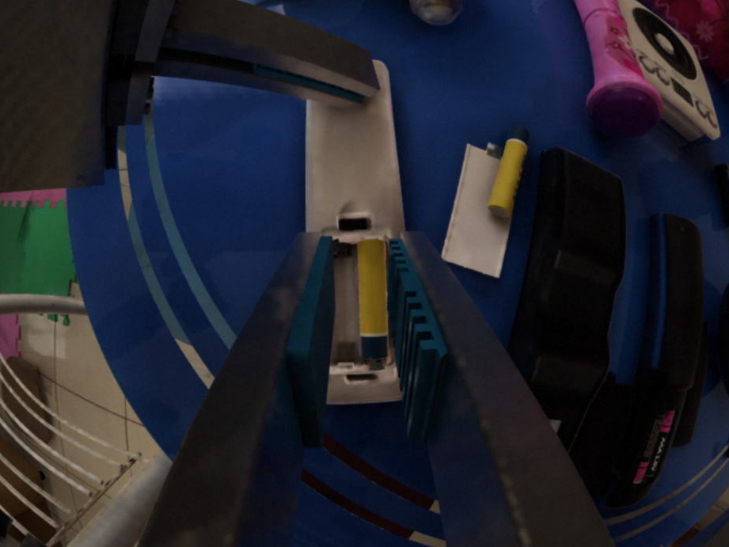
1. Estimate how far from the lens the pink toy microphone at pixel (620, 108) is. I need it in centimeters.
10.7 centimeters
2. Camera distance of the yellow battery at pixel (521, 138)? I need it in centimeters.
12.2 centimeters
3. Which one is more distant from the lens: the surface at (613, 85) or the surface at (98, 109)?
The surface at (613, 85)
